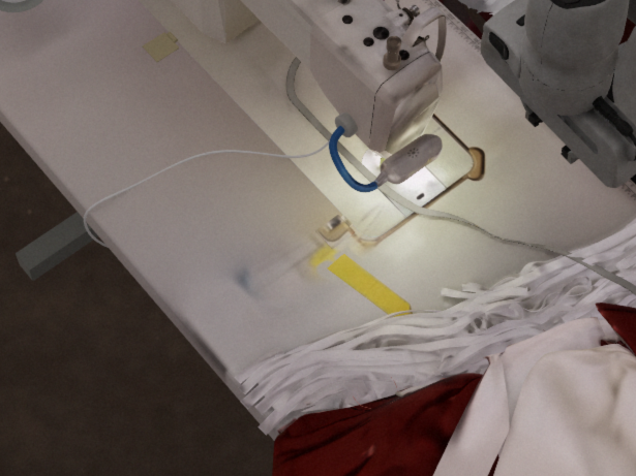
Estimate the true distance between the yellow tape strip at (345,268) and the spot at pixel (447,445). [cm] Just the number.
32
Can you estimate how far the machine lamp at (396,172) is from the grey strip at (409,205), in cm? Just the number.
14
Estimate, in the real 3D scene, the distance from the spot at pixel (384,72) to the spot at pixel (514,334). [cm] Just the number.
34
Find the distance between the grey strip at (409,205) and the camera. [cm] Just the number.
165
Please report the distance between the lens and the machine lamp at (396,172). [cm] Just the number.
152
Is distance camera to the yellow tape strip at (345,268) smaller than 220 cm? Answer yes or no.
Yes
